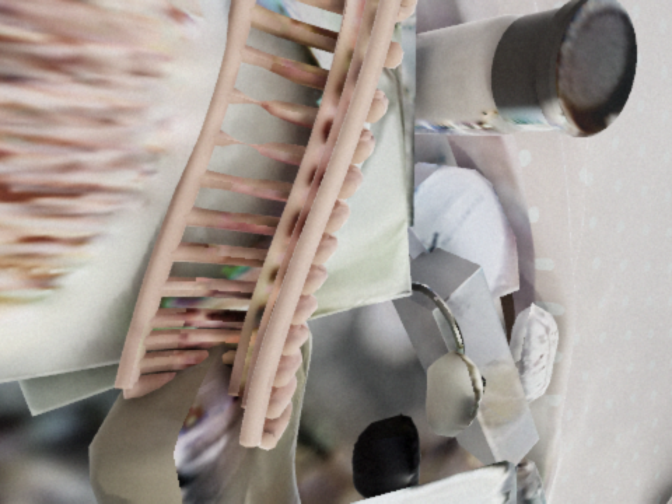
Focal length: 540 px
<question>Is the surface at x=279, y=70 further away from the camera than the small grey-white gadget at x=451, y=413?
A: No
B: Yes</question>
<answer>A</answer>
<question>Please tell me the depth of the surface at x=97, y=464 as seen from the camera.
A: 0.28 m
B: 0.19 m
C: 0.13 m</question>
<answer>C</answer>
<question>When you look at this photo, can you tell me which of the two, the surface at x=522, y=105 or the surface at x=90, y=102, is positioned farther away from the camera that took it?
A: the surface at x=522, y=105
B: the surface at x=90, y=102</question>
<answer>A</answer>
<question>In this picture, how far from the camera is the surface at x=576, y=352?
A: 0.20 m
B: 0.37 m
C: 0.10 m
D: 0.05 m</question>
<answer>B</answer>
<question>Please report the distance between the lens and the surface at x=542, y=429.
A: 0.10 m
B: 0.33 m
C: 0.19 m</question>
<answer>B</answer>
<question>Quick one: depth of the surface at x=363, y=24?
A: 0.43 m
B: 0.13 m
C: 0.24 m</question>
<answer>B</answer>
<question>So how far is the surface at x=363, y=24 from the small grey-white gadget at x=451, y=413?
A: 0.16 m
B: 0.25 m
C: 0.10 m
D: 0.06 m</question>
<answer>A</answer>
